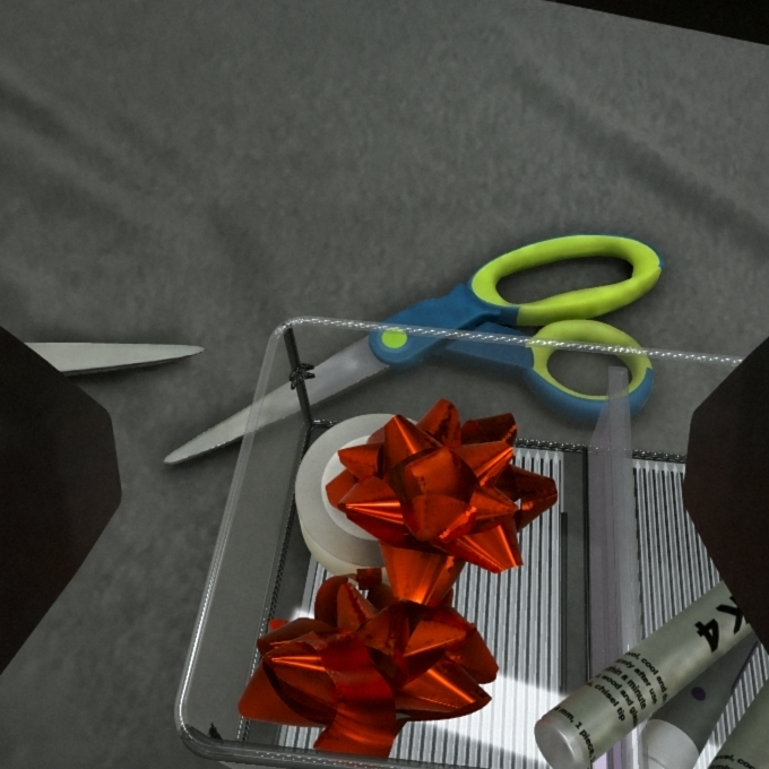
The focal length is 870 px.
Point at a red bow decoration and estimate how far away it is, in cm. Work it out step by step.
Location: (455, 506)
Edge pixels: (393, 416), (494, 573)
Size in pixels = sqrt((494 - 393)^2 + (573 - 416)^2) = 187 px
Real size: about 5.4 cm
Distance = focal length * real size / size in pixels = 870 * 5.4 / 187 = 25.1 cm
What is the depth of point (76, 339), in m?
0.334
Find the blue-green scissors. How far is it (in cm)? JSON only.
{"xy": [471, 310], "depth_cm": 33.6}
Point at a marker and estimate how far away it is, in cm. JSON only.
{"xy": [581, 713], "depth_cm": 19.6}
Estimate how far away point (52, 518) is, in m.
0.084
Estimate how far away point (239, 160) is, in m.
0.401
